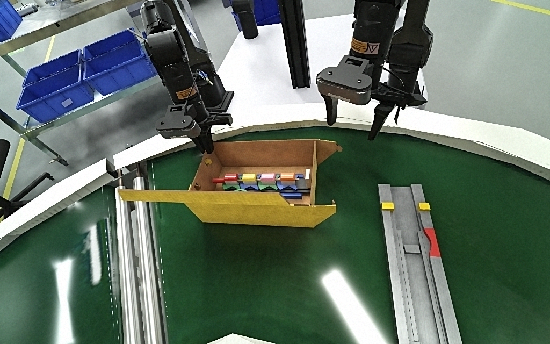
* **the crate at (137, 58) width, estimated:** 45 centimeters
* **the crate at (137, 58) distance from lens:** 193 centimeters
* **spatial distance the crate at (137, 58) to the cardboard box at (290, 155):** 187 centimeters
